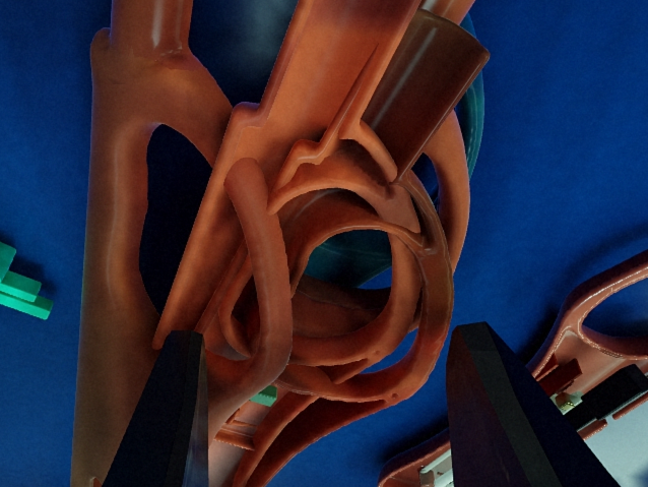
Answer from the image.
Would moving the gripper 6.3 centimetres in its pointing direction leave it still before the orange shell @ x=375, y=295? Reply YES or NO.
NO
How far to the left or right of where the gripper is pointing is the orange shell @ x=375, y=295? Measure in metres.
0.011 metres right
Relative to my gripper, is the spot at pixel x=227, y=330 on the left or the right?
left
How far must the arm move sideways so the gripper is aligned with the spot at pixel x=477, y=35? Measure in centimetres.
2.5 centimetres right
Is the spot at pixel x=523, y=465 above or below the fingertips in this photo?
below
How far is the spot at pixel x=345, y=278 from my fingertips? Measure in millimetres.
31 millimetres
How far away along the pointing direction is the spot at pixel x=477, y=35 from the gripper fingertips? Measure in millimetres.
35 millimetres
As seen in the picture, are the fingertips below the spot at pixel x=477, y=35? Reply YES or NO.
YES
